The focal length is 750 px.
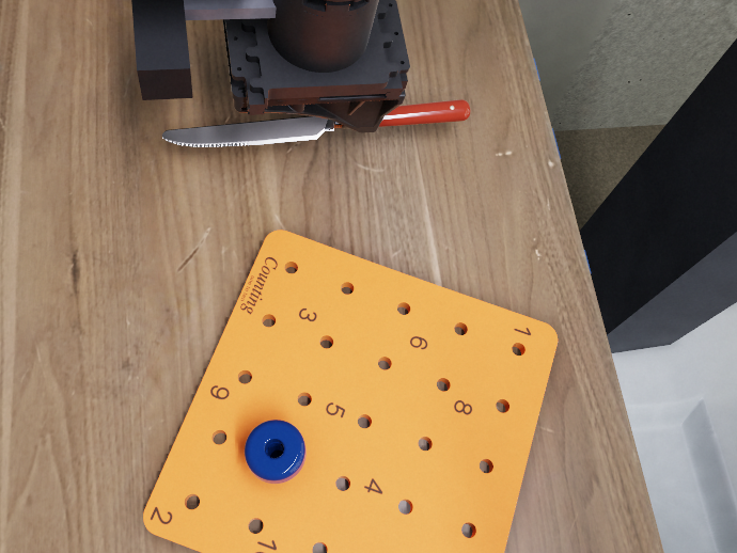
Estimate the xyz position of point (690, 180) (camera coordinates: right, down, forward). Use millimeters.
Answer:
(312, -93, 734)

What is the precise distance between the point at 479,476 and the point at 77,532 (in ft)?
0.782

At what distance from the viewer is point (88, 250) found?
0.498 metres

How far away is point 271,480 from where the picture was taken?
40.9 centimetres

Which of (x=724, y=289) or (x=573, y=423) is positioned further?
(x=724, y=289)

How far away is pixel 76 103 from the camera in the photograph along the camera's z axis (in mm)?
541

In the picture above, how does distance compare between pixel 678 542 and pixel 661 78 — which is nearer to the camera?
pixel 678 542

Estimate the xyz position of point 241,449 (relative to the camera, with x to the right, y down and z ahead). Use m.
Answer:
(-0.076, 0.104, 0.448)

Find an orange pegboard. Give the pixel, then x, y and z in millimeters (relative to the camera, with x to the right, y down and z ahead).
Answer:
[214, 470], at (-91, 115, 442)

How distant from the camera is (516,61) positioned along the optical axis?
1.957 ft

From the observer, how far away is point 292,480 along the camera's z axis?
444 millimetres

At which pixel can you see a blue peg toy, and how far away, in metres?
[263,451], 0.410 metres

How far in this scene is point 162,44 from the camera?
0.364 metres

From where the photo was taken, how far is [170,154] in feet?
1.748

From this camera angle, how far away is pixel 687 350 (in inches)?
41.85

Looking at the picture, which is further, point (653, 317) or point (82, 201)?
point (653, 317)

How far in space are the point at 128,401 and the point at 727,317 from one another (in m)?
0.915

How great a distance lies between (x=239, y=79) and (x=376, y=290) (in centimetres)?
16.4

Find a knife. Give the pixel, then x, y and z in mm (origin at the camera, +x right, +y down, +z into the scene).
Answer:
(279, 130), at (-61, -99, 510)

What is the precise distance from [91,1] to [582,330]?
0.442 meters
